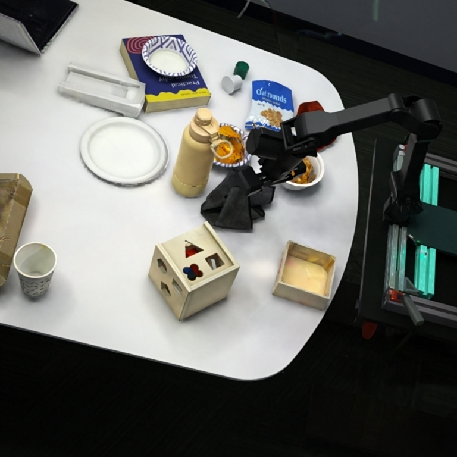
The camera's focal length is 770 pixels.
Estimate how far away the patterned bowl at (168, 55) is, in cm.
213.9
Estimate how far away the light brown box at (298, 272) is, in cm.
189.1
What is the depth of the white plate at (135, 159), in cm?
196.0
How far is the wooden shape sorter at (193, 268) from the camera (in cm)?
183.5
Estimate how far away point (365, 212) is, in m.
3.12
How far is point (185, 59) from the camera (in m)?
2.18
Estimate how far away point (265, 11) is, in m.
3.55
